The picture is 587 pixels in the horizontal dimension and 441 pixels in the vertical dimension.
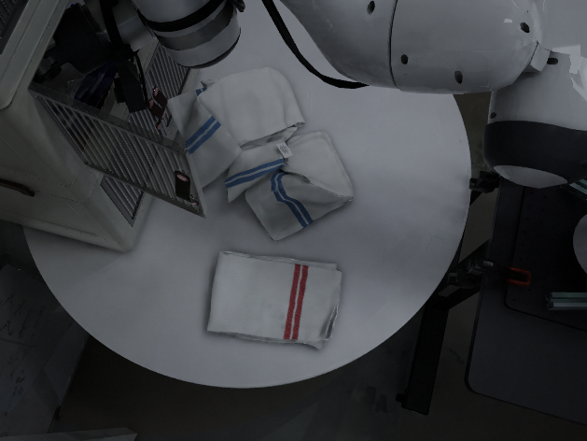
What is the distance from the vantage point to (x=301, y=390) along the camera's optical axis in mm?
1723

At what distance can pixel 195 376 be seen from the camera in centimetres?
101.6

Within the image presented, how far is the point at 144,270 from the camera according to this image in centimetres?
107.4

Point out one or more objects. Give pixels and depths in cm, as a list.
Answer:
- white towel (265, 162): 108.8 cm

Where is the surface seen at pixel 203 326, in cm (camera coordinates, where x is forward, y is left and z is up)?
(104.4, 16.4, -19.4)

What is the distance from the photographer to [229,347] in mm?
1034

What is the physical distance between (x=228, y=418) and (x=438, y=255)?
0.915 metres

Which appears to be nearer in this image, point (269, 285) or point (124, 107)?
point (124, 107)

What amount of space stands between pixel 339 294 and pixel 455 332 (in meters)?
0.881

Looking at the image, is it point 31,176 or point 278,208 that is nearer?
point 31,176

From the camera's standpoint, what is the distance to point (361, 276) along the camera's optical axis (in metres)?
1.084

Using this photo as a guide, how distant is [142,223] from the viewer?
3.604 feet

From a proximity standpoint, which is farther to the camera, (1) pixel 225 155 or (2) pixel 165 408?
(2) pixel 165 408

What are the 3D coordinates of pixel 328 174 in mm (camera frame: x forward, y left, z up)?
(1126, -68, 91)

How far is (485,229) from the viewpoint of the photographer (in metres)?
1.909

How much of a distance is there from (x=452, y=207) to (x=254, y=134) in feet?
1.378

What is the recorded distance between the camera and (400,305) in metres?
1.068

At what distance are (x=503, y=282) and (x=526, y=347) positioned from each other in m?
0.113
